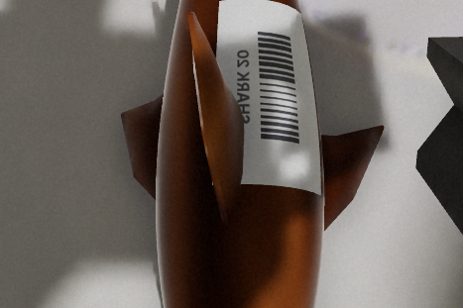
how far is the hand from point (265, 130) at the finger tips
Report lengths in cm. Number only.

4.3

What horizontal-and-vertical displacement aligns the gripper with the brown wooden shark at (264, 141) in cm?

right: 1.4 and down: 2.0

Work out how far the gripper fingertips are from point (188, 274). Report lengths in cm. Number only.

5.0

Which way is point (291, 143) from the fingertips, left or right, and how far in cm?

right: 1.9

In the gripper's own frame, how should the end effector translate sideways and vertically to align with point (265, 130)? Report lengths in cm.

right: 1.4 and down: 1.8

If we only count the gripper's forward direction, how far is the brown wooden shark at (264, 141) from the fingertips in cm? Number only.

3.5

